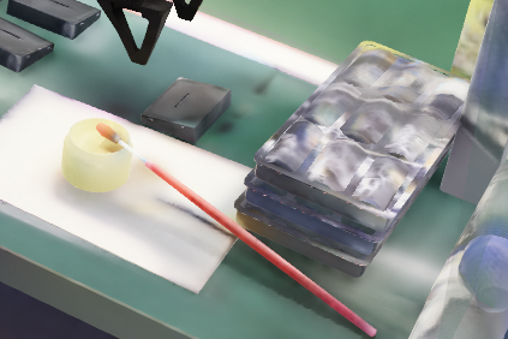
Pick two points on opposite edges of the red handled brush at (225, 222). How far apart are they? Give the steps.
Actual size ≈ 28.7 cm
Edge pixels: (97, 124), (373, 335)
Apparent size = √((373 − 97)² + (335 − 124)²) = 347 px
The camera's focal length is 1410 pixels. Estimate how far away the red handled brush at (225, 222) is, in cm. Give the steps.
Depth = focal length × actual size ÷ apparent size = 1410 × 28.7 ÷ 347 = 116.6 cm
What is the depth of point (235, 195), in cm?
121.6
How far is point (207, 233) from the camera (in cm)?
116.7
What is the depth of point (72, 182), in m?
1.191
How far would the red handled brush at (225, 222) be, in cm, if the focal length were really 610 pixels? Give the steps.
Depth = focal length × actual size ÷ apparent size = 610 × 28.7 ÷ 347 = 50.5 cm
